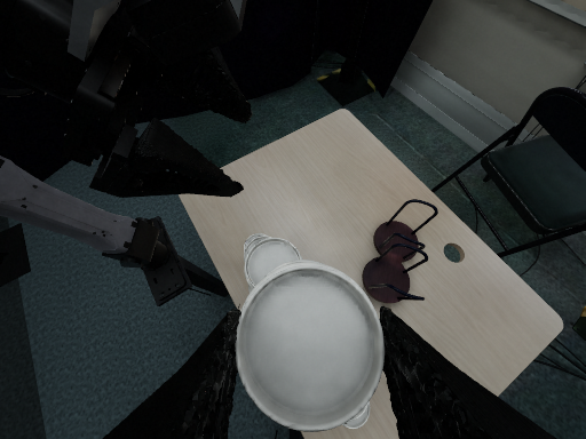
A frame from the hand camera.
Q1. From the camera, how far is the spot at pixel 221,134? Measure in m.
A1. 1.58

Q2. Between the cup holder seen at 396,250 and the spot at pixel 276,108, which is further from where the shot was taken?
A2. spot at pixel 276,108

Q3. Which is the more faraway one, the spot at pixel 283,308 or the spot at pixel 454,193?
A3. spot at pixel 454,193

